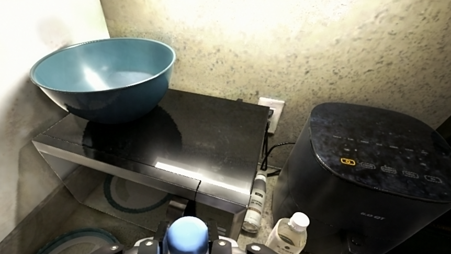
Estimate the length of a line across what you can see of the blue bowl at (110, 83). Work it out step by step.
Actual span: about 25.6 cm
Edges: (32, 80), (170, 80)
Apparent span = 170 - 32 = 138 px
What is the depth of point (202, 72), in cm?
60.6
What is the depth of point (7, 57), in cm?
39.8
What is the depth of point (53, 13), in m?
0.46
